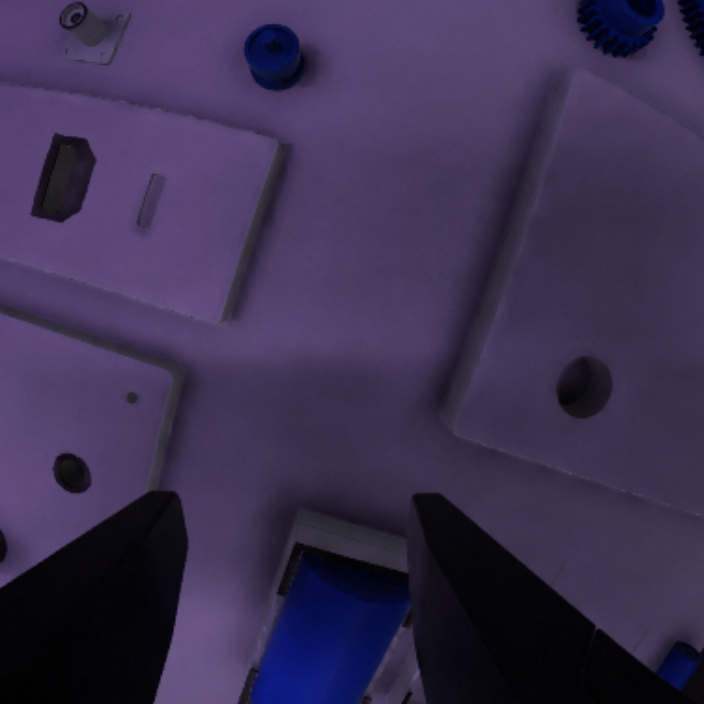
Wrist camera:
Operator: How far am I from the large blue cylinder seen at [320, 635], measured at the fingertips? In millimetres, please. Tell me briefly.
Robot: Something like 69 mm.
Operator: To point directly at the small blue gear, which way does the arm need to shift in the wrist camera view, upward or downward? Tell me briefly.
Robot: Up, in the camera frame.
Operator: what move, relative to the hand itself, reaches the small blue stepped cylinder seen at [281, 60]
In millimetres, please. Tell me briefly.
Robot: Move 8 mm left, 77 mm up and 75 mm forward.
Operator: lateral offset of the small blue gear from the gripper fingers? In millimetres, please. Tell me briefly.
Robot: Something like 83 mm right.
Operator: How far is it, along the gripper's heading, from the fingertips to the small blue gear? In millimetres, please. Tell me briefly.
Robot: Around 72 mm forward.
